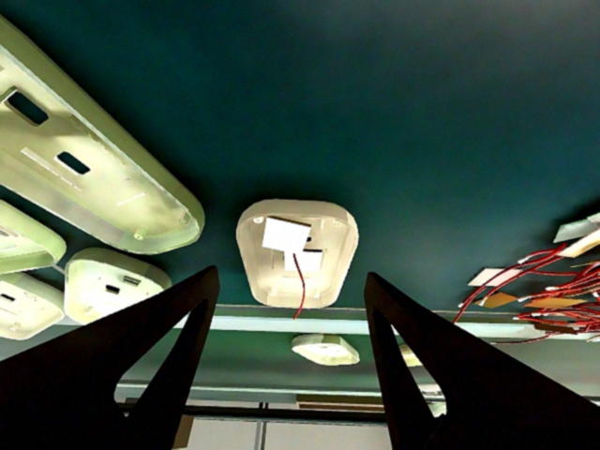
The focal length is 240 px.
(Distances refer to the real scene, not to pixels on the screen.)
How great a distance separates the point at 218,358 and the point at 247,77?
0.389 m

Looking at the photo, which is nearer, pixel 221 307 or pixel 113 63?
pixel 113 63

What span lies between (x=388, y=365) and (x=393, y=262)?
0.218 feet

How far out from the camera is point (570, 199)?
102 millimetres

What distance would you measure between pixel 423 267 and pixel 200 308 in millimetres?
126

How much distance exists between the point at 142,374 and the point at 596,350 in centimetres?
70.5

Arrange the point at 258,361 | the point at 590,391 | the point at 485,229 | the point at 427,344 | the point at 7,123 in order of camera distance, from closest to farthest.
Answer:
the point at 427,344 → the point at 7,123 → the point at 485,229 → the point at 258,361 → the point at 590,391

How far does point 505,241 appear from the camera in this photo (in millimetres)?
126

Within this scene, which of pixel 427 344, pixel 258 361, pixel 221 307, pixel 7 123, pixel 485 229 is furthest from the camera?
pixel 258 361

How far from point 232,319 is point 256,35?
0.188 m

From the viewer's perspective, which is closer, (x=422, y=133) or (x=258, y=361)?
(x=422, y=133)

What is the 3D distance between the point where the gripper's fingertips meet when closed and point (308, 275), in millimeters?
42

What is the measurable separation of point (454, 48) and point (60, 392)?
114mm

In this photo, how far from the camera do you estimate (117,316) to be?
0.064 meters

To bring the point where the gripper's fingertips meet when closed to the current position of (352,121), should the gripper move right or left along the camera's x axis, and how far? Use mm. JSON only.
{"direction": "right", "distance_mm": 21}

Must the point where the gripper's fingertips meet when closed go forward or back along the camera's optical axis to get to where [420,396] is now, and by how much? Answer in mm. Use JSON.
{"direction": "back", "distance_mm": 31}

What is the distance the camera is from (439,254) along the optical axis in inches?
5.37

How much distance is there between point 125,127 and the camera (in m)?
0.084

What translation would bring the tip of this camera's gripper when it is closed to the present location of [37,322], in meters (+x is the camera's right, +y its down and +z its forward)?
(-0.221, 0.058, 0.093)

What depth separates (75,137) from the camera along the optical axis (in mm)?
85

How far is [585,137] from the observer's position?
0.268ft

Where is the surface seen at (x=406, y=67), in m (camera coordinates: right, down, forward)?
(0.030, -0.044, 0.068)

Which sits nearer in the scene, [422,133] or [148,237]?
[422,133]

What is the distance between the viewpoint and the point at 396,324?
79 mm

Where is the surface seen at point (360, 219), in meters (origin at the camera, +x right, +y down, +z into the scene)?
(0.029, -0.002, 0.116)

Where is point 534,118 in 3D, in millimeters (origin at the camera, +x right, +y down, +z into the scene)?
(75, -34, 77)

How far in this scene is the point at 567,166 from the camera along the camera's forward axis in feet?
0.296
